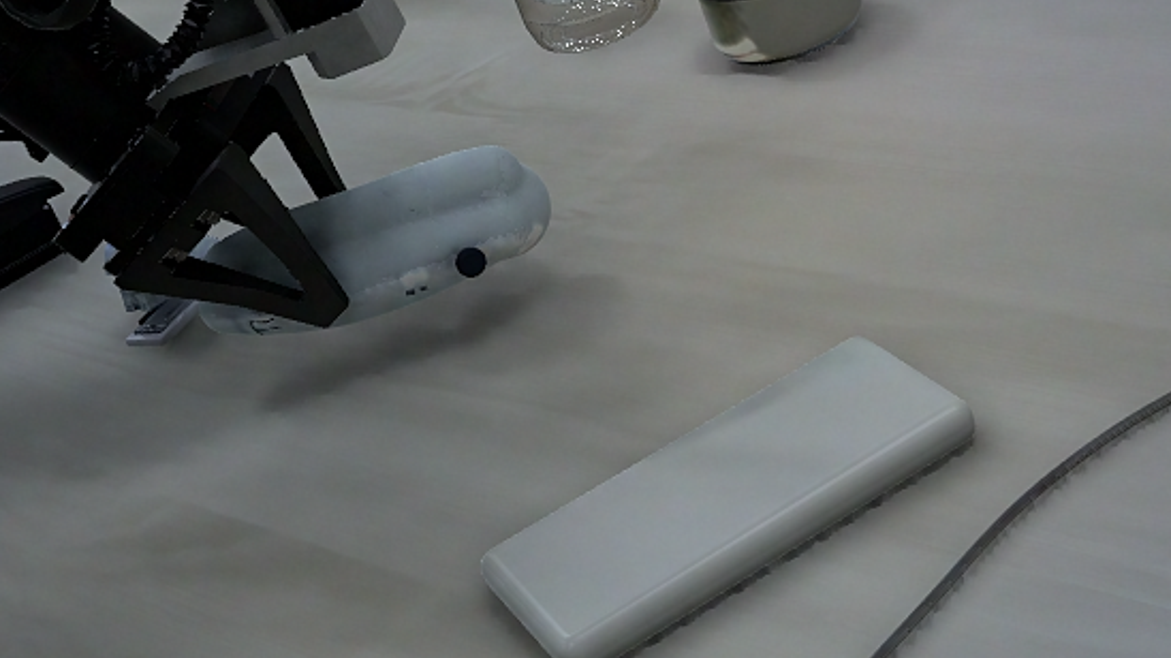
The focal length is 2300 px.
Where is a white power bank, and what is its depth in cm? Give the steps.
Position in the image: (597, 582)
Endpoints: (521, 623), (922, 375)
Apparent span = √((922 − 521)² + (623 − 375)²) = 471 px
Actual span ≈ 14.8 cm
Distance = focal length × actual span / apparent span = 2300 × 14.8 / 471 = 72.3 cm
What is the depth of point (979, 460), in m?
0.711
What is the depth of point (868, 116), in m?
0.947
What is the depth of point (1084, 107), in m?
0.895
